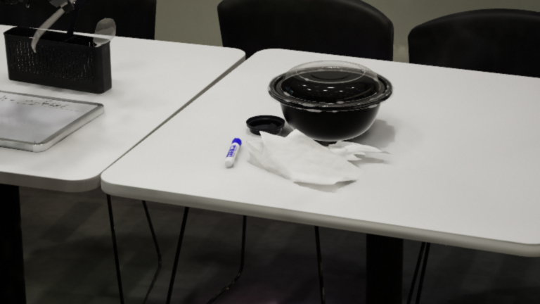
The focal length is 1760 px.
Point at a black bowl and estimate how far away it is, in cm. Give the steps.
Location: (349, 108)
Opposite edges: (271, 98), (383, 102)
Size in the image = √((383 - 271)² + (102 - 98)²) = 112 px
True size ≈ 23.0 cm
Depth = focal length × true size / size in the image = 1760 × 23.0 / 112 = 361.4 cm
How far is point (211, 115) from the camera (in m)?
3.79
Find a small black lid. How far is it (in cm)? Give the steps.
Location: (274, 122)
Opposite edges: (246, 125), (283, 125)
Size in the image = 283 - 246 = 37 px
True size ≈ 7.7 cm
Depth = focal length × true size / size in the image = 1760 × 7.7 / 37 = 366.3 cm
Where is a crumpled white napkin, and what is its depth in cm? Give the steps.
Location: (277, 150)
Opposite edges: (246, 145), (364, 171)
Size in the image = √((364 - 246)² + (171 - 145)²) = 121 px
True size ≈ 24.3 cm
Depth = focal length × true size / size in the image = 1760 × 24.3 / 121 = 353.5 cm
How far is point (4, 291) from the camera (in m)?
4.11
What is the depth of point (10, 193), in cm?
403.1
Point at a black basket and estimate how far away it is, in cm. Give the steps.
Location: (79, 55)
Opposite edges: (53, 87), (61, 32)
Size in the image = √((61 - 53)² + (87 - 32)²) = 56 px
True size ≈ 12.6 cm
Depth = focal length × true size / size in the image = 1760 × 12.6 / 56 = 396.0 cm
